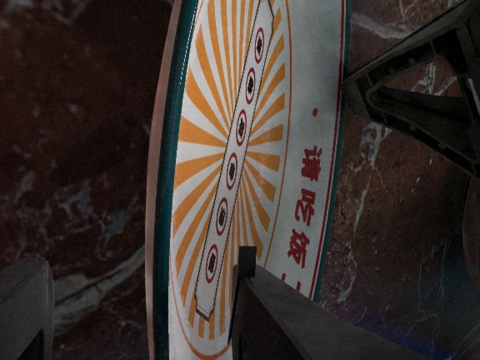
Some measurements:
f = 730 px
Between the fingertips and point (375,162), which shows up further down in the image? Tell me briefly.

The fingertips are further down in the image.

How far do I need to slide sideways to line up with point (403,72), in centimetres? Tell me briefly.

9.2 cm to the right, approximately.

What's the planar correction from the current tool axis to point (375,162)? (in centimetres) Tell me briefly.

Shift 10.5 cm to the right and 6.6 cm down.

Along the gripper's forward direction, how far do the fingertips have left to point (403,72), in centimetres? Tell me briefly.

Point (403,72) is 14.9 cm ahead.

